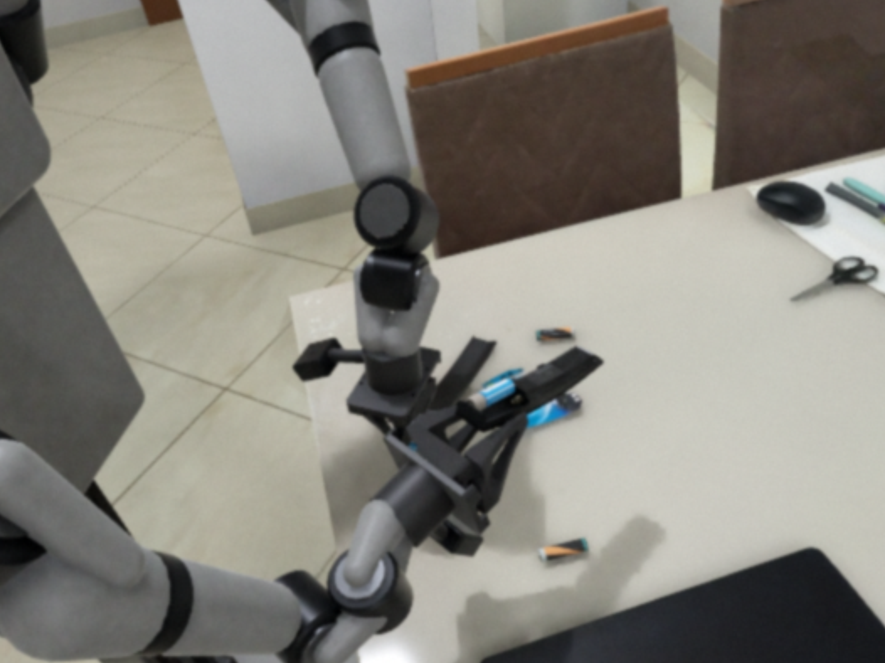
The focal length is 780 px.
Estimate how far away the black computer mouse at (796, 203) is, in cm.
107.4
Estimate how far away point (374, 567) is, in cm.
59.3
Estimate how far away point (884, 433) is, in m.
0.849
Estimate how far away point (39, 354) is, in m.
0.702
